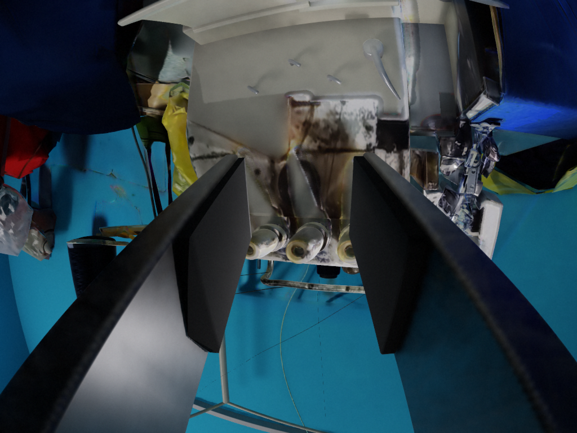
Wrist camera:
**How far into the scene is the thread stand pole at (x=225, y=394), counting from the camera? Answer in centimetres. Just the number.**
59

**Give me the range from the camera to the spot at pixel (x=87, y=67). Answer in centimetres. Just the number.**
15

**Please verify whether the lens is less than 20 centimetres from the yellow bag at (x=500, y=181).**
No

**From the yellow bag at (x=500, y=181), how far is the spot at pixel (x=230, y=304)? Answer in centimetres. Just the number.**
52

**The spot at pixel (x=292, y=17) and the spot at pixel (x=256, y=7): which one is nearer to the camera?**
spot at pixel (x=256, y=7)

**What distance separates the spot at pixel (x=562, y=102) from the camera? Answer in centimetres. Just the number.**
9

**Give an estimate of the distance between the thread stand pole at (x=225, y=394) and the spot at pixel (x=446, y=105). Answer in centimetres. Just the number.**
70

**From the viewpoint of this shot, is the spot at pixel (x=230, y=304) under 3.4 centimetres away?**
No

